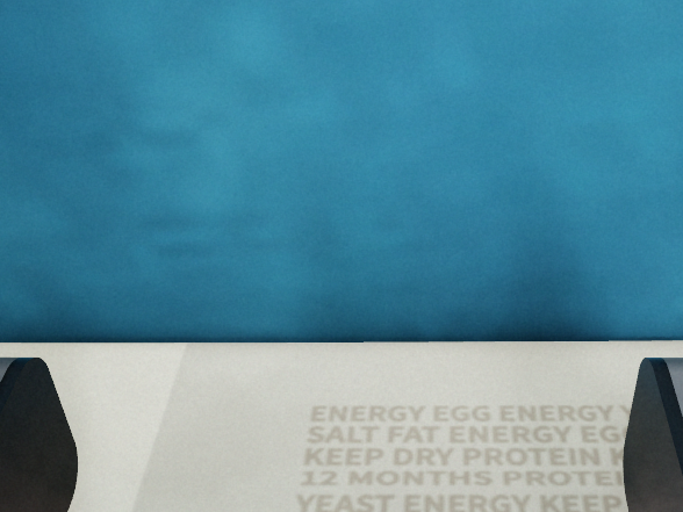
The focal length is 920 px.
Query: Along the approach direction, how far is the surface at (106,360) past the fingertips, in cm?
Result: It's 2.6 centimetres.
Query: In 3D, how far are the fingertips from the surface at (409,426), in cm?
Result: Something like 2.2 centimetres.
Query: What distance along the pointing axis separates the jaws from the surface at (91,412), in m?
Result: 0.016 metres along the approach axis.
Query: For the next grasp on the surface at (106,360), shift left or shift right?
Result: Left.
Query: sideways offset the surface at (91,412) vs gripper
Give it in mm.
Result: Roughly 38 millimetres left for the surface at (91,412).
